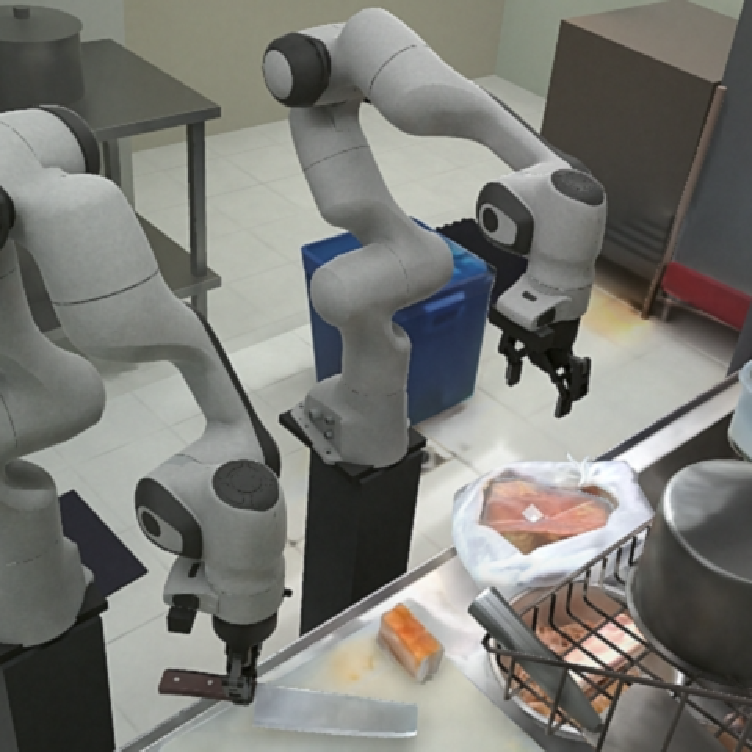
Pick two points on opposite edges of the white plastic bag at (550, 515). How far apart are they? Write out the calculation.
Actual size: about 31.5 cm
Edges: (459, 555), (639, 477)
Size in the image = sqrt((639 - 459)^2 + (555 - 477)^2) = 196 px
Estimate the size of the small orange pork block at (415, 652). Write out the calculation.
Actual size: about 10.4 cm
Edges: (380, 617), (435, 671)
Size in the image = sqrt((435 - 380)^2 + (671 - 617)^2) = 77 px
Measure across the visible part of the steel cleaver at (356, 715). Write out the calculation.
Actual size: about 20.6 cm
Edges: (251, 702), (416, 723)
Size in the image = sqrt((416 - 251)^2 + (723 - 702)^2) = 166 px
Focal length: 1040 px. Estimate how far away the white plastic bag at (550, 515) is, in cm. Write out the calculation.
Depth = focal length * actual size / size in the image = 1040 * 31.5 / 196 = 167.1 cm
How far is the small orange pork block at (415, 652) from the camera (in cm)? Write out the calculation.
Depth = focal length * actual size / size in the image = 1040 * 10.4 / 77 = 140.5 cm
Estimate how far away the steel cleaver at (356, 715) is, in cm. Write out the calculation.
Depth = focal length * actual size / size in the image = 1040 * 20.6 / 166 = 129.1 cm
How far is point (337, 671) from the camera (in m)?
1.391
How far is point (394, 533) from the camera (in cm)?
189.8
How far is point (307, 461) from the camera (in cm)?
301.8
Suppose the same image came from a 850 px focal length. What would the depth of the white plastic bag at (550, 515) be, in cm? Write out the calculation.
Depth = focal length * actual size / size in the image = 850 * 31.5 / 196 = 136.6 cm
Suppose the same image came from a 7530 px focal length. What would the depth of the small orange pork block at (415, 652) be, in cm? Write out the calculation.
Depth = focal length * actual size / size in the image = 7530 * 10.4 / 77 = 1017.0 cm
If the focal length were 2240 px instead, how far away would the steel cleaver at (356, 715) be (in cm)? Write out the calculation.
Depth = focal length * actual size / size in the image = 2240 * 20.6 / 166 = 278.0 cm
